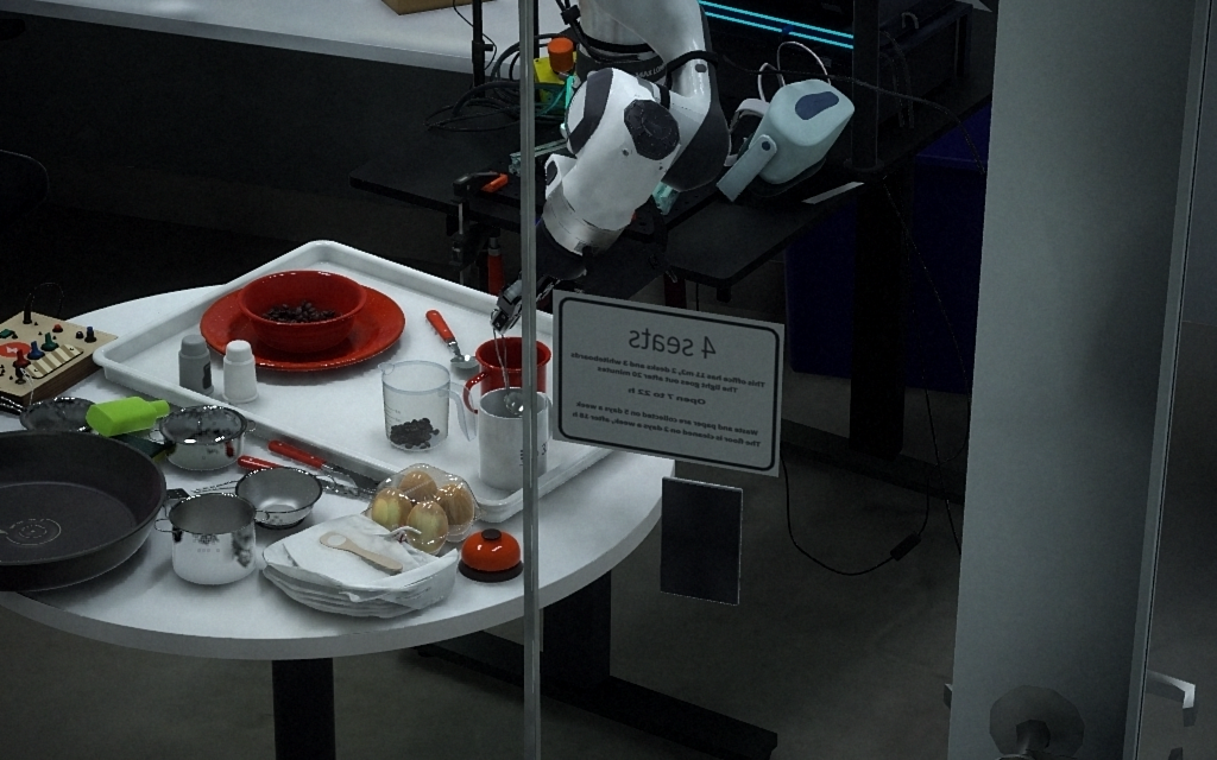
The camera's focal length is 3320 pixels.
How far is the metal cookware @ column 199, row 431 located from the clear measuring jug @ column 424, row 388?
Around 0.28 metres.
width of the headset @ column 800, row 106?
Roughly 0.14 metres.
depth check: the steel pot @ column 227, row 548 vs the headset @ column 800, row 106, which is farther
I'd go with the headset.
